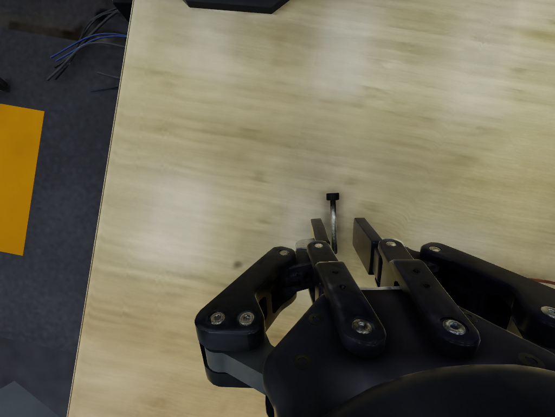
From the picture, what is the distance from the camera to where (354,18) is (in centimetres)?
18.5

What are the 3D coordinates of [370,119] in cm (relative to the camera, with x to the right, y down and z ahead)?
(7.2, -6.9, 18.7)

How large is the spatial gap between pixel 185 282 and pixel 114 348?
8.2 centimetres

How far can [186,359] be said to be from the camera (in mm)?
197

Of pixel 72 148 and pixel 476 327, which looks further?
pixel 72 148

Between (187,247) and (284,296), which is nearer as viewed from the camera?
(284,296)

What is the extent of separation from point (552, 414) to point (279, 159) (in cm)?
17.5

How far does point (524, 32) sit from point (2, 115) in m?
1.539

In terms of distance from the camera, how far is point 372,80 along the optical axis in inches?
7.32

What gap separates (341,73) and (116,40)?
3.836 feet

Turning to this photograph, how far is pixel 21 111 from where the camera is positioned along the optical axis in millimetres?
974

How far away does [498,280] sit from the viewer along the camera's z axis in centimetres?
9.2

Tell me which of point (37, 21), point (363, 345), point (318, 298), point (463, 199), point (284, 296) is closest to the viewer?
point (363, 345)

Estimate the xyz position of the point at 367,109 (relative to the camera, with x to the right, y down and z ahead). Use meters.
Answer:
(0.069, -0.076, 0.187)

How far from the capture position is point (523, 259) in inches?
7.28

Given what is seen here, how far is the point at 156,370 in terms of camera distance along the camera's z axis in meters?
0.199

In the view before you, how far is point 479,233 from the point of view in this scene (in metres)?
0.186

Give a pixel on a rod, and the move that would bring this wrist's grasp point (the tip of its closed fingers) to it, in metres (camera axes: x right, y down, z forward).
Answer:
(335,196), offset (0.001, -0.025, 0.009)
